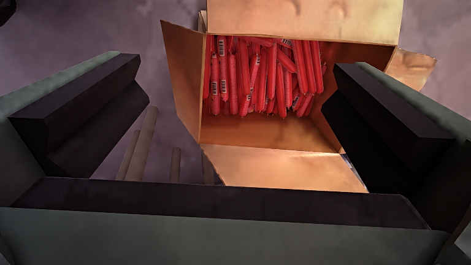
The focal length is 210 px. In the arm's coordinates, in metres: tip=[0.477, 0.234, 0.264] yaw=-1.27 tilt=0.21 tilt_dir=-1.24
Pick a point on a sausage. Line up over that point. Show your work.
Sausage: pixel (252, 67)
Going straight down, the gripper lands at: (208, 18)
Gap right in the image ≈ 0.095 m
Gap up in the image ≈ -0.103 m
Image right, in the arm's axes = (cos(yaw), sin(yaw)) = (cos(-1.27), sin(-1.27)) = (0.296, -0.955)
Image up, in the arm's axes = (-sin(yaw), cos(yaw)) = (0.955, 0.296)
Move = gap right × image right + gap up × image up = 0.095 × (0.296, -0.955) + (-0.103) × (0.955, 0.296) = (-0.070, -0.121) m
Target = tip + move = (0.477, 0.234) + (-0.070, -0.121) = (0.407, 0.113) m
Distance to move = √((-0.070)² + (-0.121)²) = 0.140 m
Lined up to begin with (within 0.02 m)? 0.140 ≥ 0.02, so no
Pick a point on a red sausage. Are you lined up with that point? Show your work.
Red sausage: pixel (270, 81)
Going straight down, the gripper lands at: (208, 18)
Gap right in the image ≈ 0.135 m
Gap up in the image ≈ -0.134 m
Image right, in the arm's axes = (cos(yaw), sin(yaw)) = (cos(-1.27), sin(-1.27)) = (0.296, -0.955)
Image up, in the arm's axes = (-sin(yaw), cos(yaw)) = (0.955, 0.296)
Move = gap right × image right + gap up × image up = 0.135 × (0.296, -0.955) + (-0.134) × (0.955, 0.296) = (-0.088, -0.169) m
Target = tip + move = (0.477, 0.234) + (-0.088, -0.169) = (0.389, 0.065) m
Distance to move = √((-0.088)² + (-0.169)²) = 0.191 m
Lined up (within 0.02 m)? 0.191 ≥ 0.02, so no
